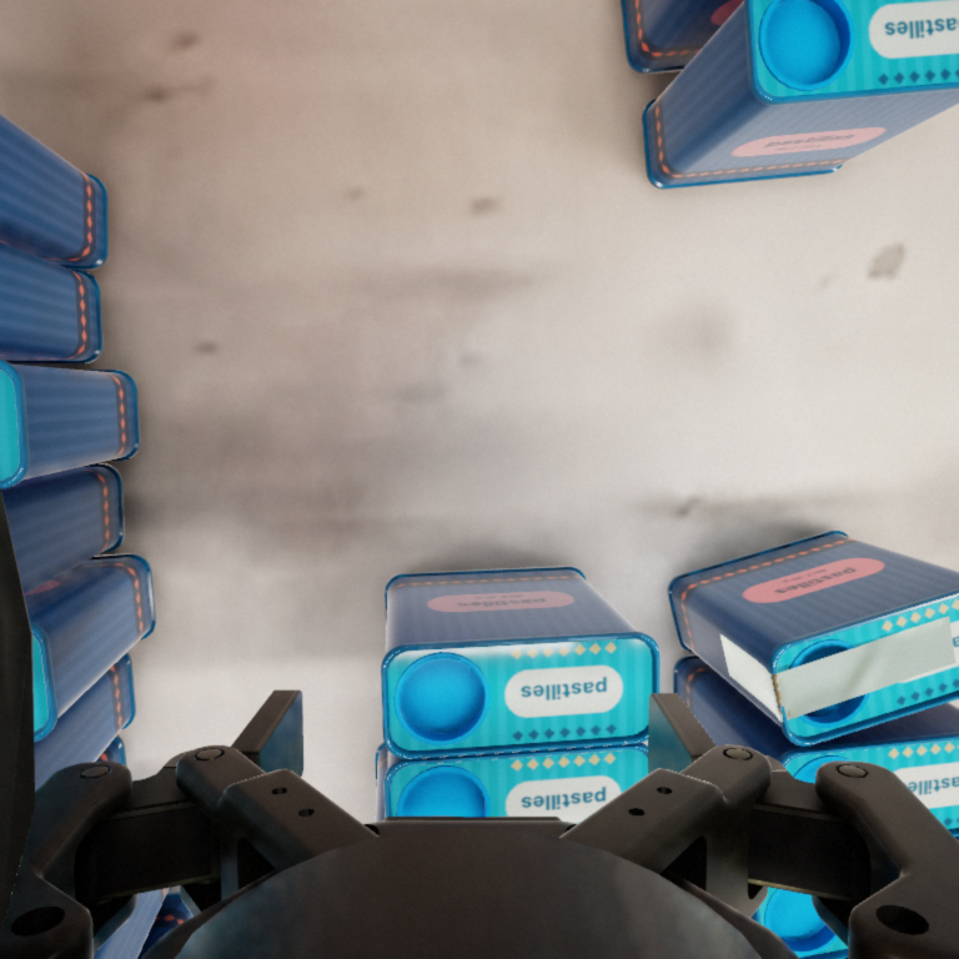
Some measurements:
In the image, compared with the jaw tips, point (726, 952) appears lower.
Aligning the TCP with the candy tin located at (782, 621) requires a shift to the right.
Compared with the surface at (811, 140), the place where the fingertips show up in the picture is lower.
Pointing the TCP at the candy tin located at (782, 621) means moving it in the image up.
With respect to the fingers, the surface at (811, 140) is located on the right.
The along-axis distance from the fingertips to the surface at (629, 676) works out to 1.1 inches.
